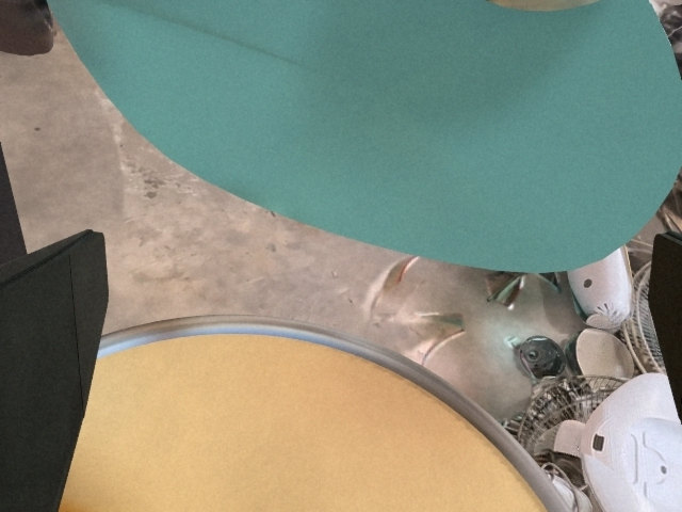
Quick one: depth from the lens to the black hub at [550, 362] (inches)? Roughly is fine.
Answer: about 44 in
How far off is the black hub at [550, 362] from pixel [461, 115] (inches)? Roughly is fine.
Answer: about 37 in
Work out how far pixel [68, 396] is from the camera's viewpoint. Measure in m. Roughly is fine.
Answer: about 0.10 m
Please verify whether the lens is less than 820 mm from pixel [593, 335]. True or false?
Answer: false
